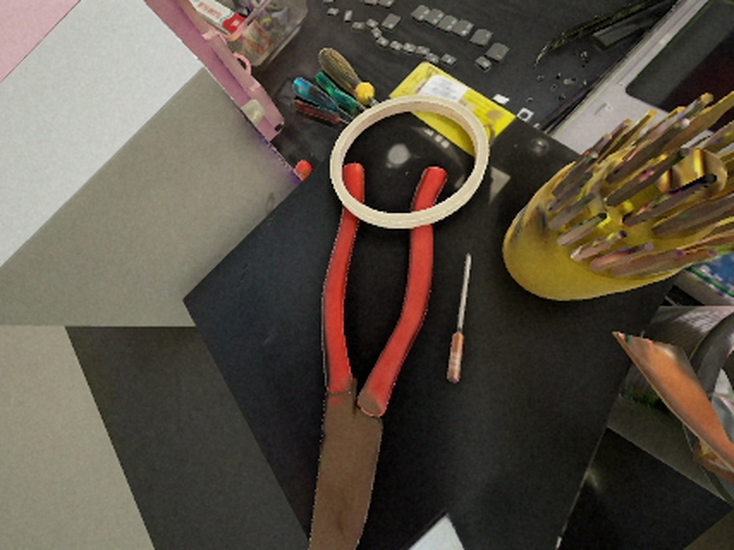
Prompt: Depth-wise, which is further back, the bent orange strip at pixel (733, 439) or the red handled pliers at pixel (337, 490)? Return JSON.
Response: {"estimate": "red handled pliers"}

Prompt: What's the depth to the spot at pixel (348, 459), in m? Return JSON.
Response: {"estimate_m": 0.128}

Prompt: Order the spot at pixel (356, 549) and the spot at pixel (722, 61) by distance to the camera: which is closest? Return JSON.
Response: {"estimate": "spot at pixel (356, 549)"}

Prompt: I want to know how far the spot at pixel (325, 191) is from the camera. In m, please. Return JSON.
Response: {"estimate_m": 0.166}

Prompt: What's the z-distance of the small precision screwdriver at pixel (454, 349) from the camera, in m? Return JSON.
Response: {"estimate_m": 0.129}

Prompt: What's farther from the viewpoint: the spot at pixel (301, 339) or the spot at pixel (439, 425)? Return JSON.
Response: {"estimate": "spot at pixel (301, 339)"}

